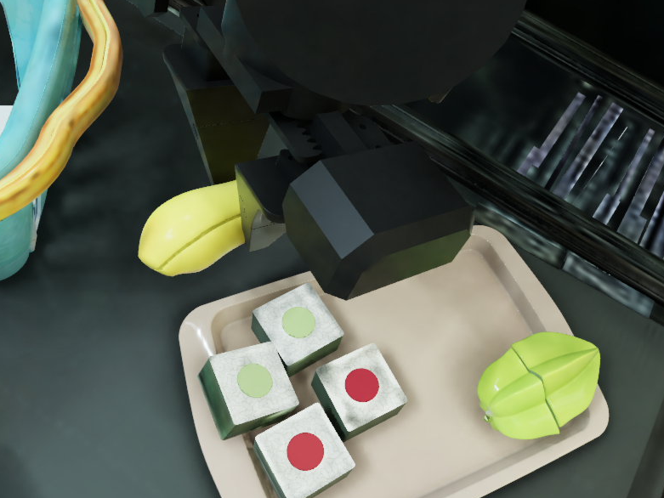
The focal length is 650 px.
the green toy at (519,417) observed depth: 341mm
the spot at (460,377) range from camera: 377mm
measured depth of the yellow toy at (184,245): 281mm
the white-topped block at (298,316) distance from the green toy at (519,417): 130mm
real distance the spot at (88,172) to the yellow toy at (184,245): 166mm
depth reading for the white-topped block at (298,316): 357mm
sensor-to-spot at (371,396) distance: 339mm
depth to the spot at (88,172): 414mm
